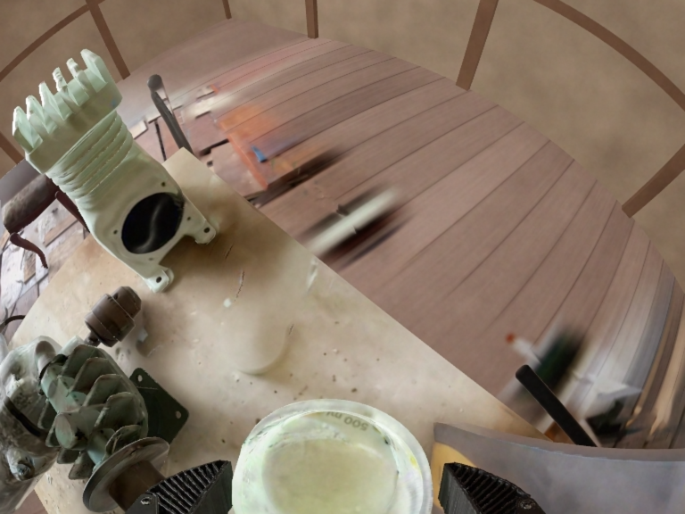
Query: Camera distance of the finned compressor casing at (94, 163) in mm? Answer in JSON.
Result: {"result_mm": 189}
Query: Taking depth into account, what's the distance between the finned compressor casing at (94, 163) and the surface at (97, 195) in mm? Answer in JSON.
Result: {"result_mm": 31}
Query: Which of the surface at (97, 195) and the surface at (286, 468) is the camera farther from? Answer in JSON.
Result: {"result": "surface at (97, 195)"}
